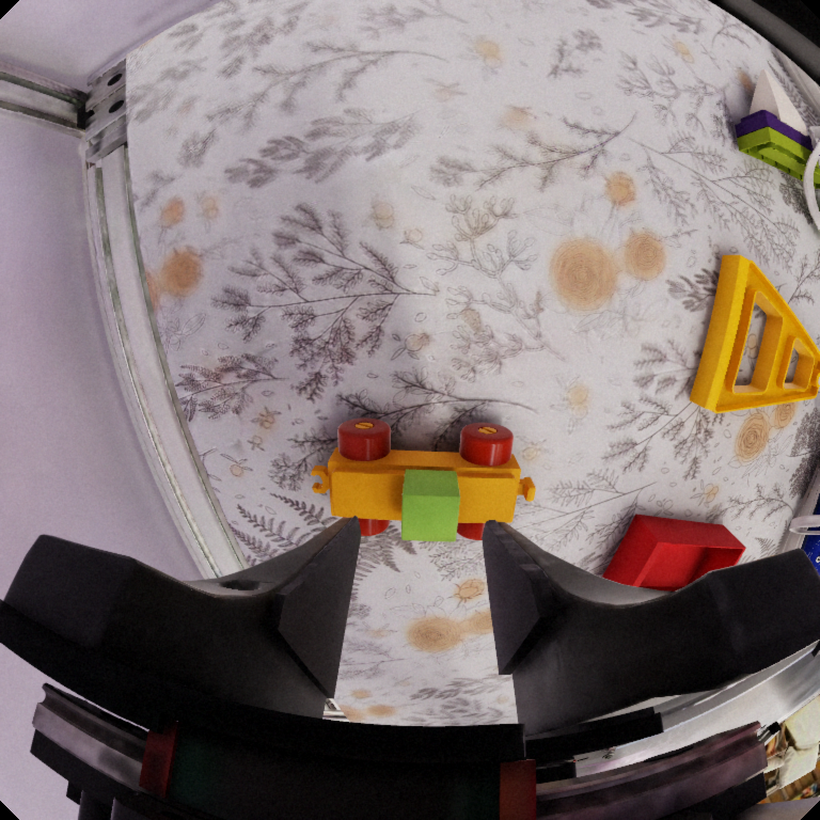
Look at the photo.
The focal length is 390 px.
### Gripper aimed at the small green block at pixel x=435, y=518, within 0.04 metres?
yes

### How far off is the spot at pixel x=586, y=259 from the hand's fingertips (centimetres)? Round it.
15 centimetres

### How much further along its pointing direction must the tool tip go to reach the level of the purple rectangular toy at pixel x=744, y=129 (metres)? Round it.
0.14 metres

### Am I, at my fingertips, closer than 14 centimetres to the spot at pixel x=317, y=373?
yes

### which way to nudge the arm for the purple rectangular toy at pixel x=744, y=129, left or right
right

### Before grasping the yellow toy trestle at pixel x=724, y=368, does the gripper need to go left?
no

